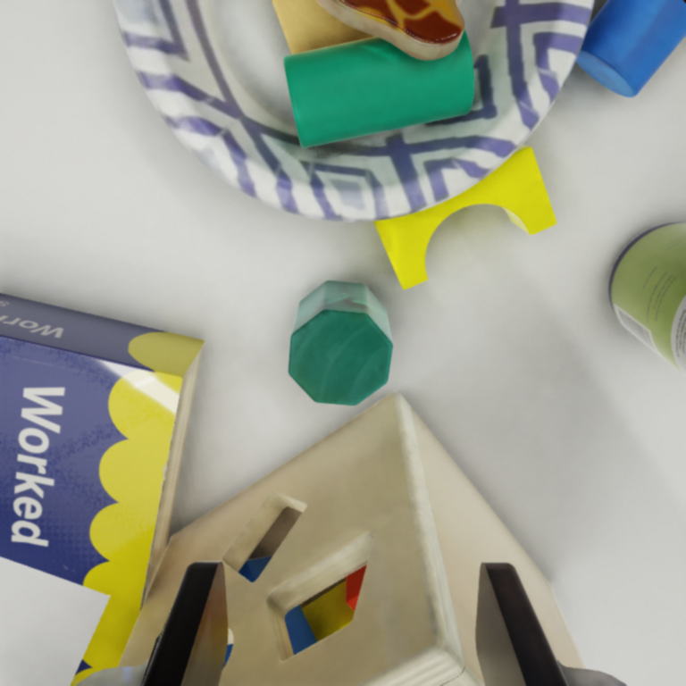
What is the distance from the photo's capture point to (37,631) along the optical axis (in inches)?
10.74

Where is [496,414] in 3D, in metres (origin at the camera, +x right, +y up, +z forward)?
(0.071, -0.033, 0.284)

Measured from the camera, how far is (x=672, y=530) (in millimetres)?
307

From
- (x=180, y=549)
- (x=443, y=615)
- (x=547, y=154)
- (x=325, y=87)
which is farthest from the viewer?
(x=180, y=549)

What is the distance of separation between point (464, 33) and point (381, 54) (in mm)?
27

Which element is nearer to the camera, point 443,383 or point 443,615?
point 443,615

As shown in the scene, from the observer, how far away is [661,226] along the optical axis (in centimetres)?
24.6

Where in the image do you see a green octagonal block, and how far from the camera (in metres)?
(342,329), 0.224 metres

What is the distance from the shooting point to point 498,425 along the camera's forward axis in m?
0.286

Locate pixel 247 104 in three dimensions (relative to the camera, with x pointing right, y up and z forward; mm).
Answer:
(-35, 87, 224)

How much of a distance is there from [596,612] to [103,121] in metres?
0.334

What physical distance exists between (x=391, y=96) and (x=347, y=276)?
8.1 cm

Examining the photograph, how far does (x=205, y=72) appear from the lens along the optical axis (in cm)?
21.2

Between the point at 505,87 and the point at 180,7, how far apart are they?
0.111 m

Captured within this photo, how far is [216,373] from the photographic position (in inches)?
10.91

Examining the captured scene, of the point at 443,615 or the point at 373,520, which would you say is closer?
the point at 443,615

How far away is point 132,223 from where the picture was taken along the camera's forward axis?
25.3 cm

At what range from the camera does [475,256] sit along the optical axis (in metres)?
0.257
